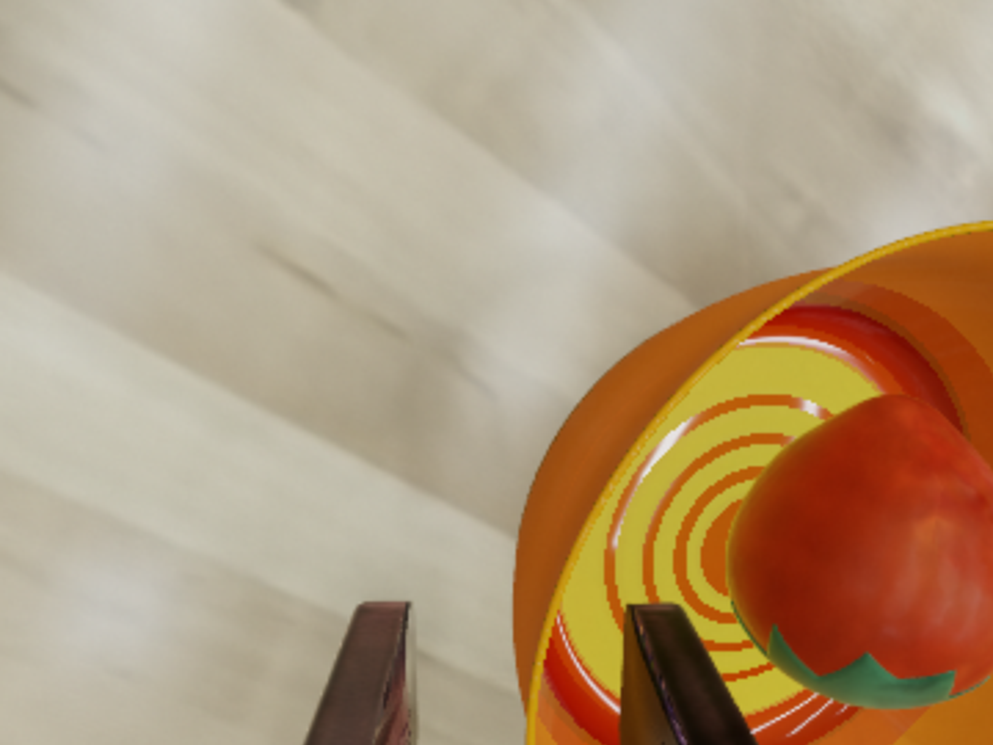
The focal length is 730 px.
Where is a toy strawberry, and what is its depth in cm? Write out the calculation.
Position in the image: (873, 600)
Opposite edges: (779, 670), (985, 463)
Size in pixels = sqrt((985 - 779)**2 + (670 - 463)**2) = 292 px
Actual size ~ 4.4 cm
Depth = focal length * actual size / size in pixels = 730 * 4.4 / 292 = 11.0 cm
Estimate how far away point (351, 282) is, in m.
0.114
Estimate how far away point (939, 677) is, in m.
0.104
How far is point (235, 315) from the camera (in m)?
0.111
